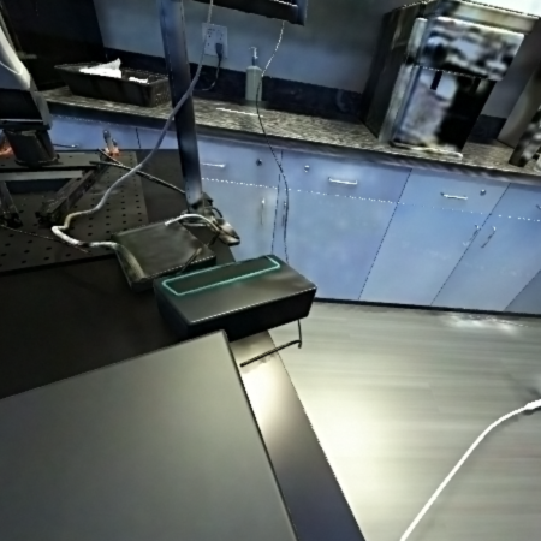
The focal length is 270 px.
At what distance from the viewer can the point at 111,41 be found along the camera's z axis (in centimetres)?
127.3

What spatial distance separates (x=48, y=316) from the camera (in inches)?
15.14

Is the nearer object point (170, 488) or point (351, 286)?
point (170, 488)

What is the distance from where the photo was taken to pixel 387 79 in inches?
37.40

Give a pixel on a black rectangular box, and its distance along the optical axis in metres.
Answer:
(247,289), 0.350 metres

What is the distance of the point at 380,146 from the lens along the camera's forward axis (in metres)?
0.949

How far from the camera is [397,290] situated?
1374 millimetres

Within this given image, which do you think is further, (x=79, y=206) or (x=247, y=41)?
(x=247, y=41)

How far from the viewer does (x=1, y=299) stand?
0.401 metres

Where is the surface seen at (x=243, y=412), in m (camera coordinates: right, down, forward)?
(-0.017, 0.109, 0.221)

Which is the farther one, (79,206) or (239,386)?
(79,206)

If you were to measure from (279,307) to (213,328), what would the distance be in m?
0.083

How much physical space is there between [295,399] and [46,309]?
336 millimetres

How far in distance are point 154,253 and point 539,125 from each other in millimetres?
1332

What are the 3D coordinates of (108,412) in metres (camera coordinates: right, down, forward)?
(-0.113, 0.102, 0.220)

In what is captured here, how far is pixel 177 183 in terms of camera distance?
68.6 cm

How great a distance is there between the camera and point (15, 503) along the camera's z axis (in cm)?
18.4

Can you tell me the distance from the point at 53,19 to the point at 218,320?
4.204 ft

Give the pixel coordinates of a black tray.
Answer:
(106, 85)
